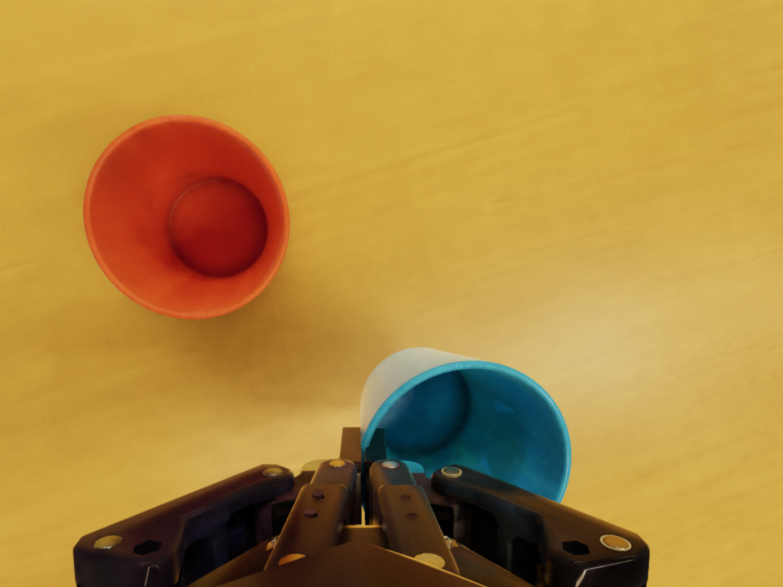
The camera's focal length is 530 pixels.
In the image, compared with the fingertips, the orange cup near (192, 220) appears higher.
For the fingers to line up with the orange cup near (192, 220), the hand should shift 0.09 m left.
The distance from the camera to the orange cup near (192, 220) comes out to 0.28 m.
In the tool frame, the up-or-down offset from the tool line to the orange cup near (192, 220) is 0.09 m up.
